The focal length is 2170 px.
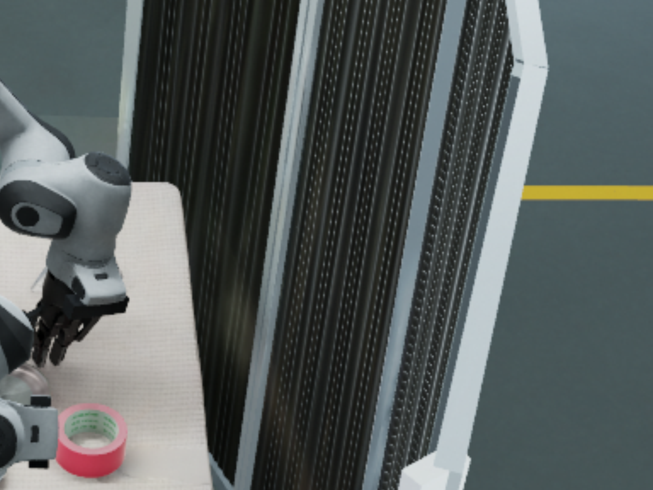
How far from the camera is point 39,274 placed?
325.8cm

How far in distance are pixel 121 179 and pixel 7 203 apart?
15.7 cm

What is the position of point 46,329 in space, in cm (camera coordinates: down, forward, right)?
(11.9, 305.5, -39.6)

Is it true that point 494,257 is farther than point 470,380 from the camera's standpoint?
Yes

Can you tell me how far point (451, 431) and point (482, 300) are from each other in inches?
6.34

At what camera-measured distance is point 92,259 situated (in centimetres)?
295.6

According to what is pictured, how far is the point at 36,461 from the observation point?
8.779 ft

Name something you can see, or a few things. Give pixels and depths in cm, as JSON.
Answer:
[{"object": "red tape", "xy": [104, 426], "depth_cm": 304.9}]

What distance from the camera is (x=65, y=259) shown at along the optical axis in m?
2.959

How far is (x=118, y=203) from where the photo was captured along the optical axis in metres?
2.916

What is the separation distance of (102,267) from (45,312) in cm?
11.5

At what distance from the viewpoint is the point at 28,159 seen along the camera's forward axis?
2934 mm

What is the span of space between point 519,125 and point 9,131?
1145mm

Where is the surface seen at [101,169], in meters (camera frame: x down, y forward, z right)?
(-0.102, 2.906, -0.303)

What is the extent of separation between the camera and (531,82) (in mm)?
2065

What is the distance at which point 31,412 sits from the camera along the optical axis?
2.644 m
